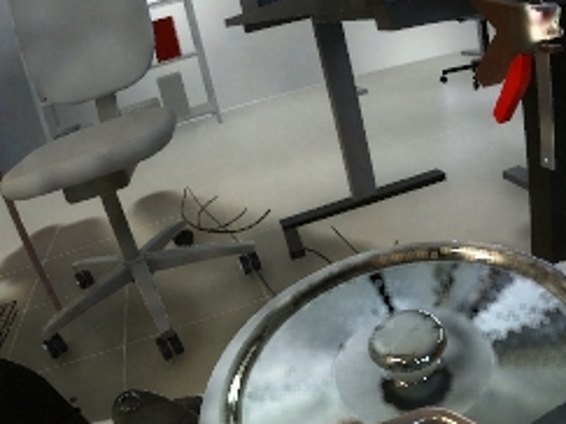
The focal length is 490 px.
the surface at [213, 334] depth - 1179 millimetres
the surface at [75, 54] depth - 1391 millimetres
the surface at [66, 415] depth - 577 millimetres
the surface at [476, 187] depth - 1561 millimetres
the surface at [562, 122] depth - 554 millimetres
